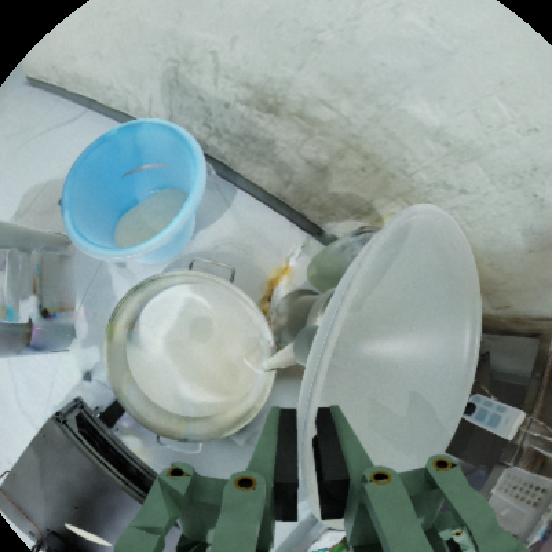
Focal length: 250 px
Distance, the grey plastic stool at column 14, row 336 to the blue plastic container at column 149, row 222? I need it in metres. Tell me briefly.

It comes to 0.478 meters.

Depth of the blue plastic container at column 149, row 222 from the viewer? I need it in metres. Tell me briefly.

0.633 meters or so.

Guess how far the grey plastic stool at column 14, row 336 is from the lens. I need it in metres. Tell me briefly.

Maybe 0.346 meters.

Looking at this photo, what's the depth of the steel pot at column 113, row 369? I need it in metres. Tell me briefly.

0.482 meters, roughly.

what is distance of pixel column 441, row 359 to the camera
I need it in metres. Tell me briefly.

I'd say 0.208 meters.

Which is at a greater distance from the camera, pixel column 471, row 336 or pixel column 76, row 178? Tell me briefly.

That's pixel column 76, row 178.

Can you tell if pixel column 165, row 203 is more than 0.51 meters away from the camera? Reply YES or NO.

YES

